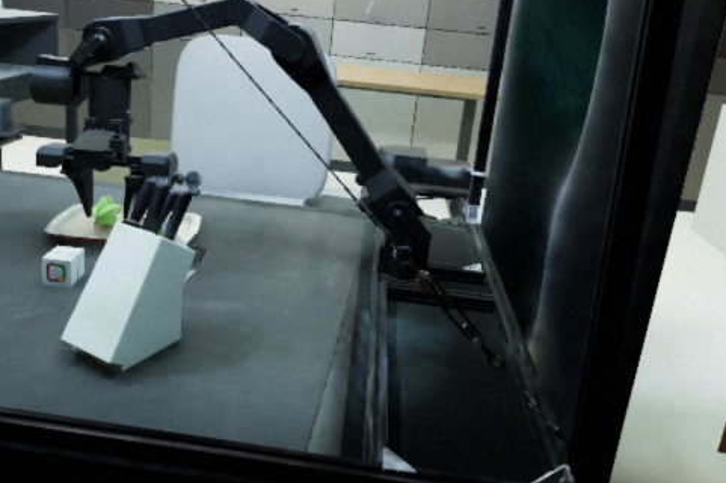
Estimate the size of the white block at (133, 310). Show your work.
True span ≈ 14.0 cm
Edge pixels: (107, 366), (167, 240)
Span in pixels = √((167 - 107)² + (366 - 240)²) = 140 px
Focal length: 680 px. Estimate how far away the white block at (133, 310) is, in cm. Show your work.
Distance from the camera = focal length · true span / span in pixels = 680 · 14.0 / 140 = 68.0 cm
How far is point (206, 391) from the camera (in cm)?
69.3
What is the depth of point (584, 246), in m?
0.623
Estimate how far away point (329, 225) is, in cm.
121.3
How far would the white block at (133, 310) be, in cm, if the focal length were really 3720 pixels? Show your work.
Distance from the camera = focal length · true span / span in pixels = 3720 · 14.0 / 140 = 372.0 cm
